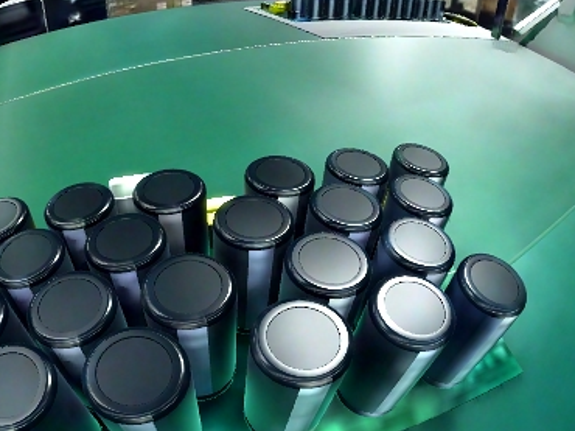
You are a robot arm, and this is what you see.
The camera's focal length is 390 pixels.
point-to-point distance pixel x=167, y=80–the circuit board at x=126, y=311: 0.380 m
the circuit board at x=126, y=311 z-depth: 0.154 m
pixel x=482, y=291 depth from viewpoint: 0.147 m
